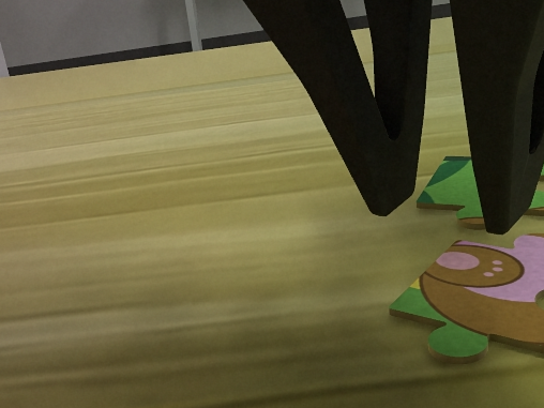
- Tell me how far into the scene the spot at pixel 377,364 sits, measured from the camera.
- 181 millimeters.
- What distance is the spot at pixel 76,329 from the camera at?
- About 209 millimeters from the camera.
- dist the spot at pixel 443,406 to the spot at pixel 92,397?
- Just about 78 millimeters.
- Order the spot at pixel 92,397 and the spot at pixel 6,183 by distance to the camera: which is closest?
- Looks like the spot at pixel 92,397.
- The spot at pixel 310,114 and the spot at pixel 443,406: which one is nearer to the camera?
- It looks like the spot at pixel 443,406 is nearer.
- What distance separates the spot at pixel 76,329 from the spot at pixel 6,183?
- Close to 136 millimeters.
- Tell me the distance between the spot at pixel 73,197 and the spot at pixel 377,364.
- Approximately 161 millimeters.
